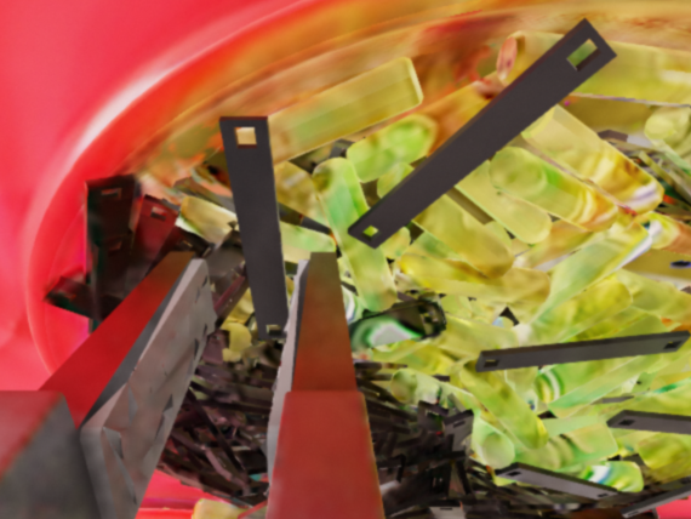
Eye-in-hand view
Any idea how far the spot at <165, 320> is from the spot at <373, 329>? In millimeters, please. Answer: 59
How far away does the spot at <507, 181> sit from the point where this was shot? In millimeters, please. Answer: 90
So how much further back is the spot at <681, 287> than the spot at <165, 9>, then? In millimeters, please. Answer: 57
Which lies at a shorter distance from the camera: the spot at <360, 49> or the spot at <373, 329>? Answer: spot at <360, 49>
Please tell me the depth of the spot at <79, 412> as seen from the camera. In millimeters, please. Answer: 46
Tell me the distance between the camera and the spot at <165, 320>. In millimeters, please. Answer: 62
Next, the distance between the spot at <165, 9> and the spot at <360, 49>. In millimeters, please. Answer: 39
How far would I have to move to get from the spot at <507, 181> to the spot at <79, 412> in a straight line? In millimeters, please. Answer: 79
